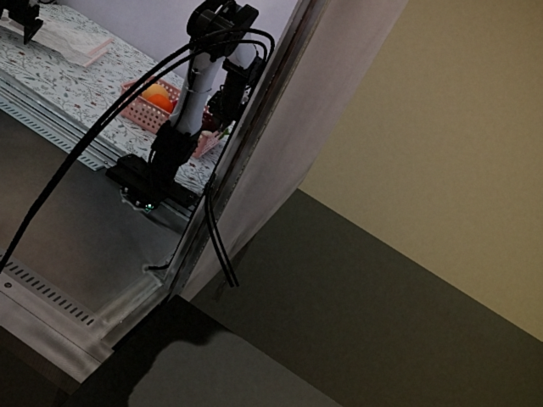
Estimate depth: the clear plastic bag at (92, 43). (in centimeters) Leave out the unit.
160.7
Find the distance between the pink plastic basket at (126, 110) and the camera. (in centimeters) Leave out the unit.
144.3
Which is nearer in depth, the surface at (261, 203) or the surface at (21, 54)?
surface at (261, 203)
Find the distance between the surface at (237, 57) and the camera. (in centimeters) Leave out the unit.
114.5
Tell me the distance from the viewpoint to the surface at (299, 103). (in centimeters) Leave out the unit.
92.5
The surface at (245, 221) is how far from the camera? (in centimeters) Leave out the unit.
114.9
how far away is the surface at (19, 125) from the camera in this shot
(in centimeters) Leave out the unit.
113.4
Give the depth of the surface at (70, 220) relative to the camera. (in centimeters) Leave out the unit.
94.7
